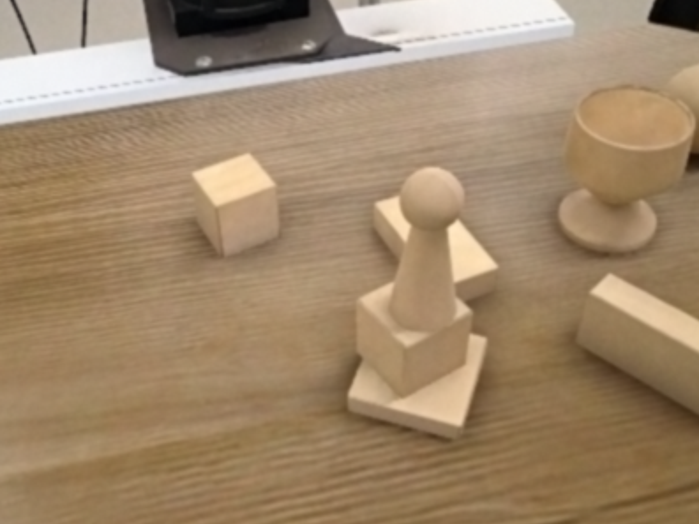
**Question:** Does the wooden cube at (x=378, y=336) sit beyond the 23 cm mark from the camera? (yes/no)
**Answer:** Yes.

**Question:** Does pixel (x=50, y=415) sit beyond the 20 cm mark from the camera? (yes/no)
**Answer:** Yes.

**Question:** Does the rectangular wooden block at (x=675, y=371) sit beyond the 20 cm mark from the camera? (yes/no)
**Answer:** Yes.

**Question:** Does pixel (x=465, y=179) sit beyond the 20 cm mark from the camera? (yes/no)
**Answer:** Yes.

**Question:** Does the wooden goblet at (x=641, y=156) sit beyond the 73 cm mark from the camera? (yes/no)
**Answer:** No.

